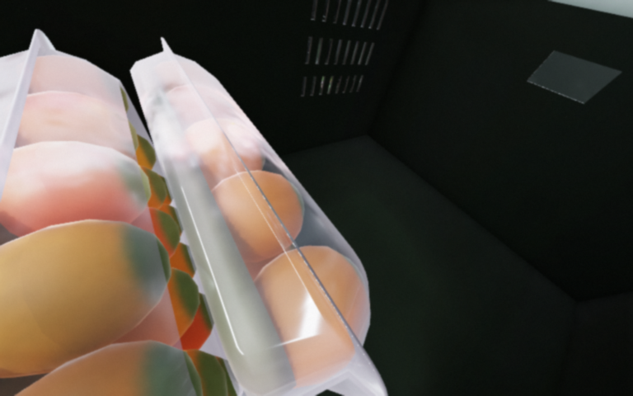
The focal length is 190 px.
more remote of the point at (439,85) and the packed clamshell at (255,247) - the point at (439,85)
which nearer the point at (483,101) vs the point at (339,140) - the point at (483,101)
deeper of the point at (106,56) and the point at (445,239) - the point at (445,239)
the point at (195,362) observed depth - 8.1 cm
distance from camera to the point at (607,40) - 16.9 cm
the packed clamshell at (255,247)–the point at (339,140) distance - 33.8 cm
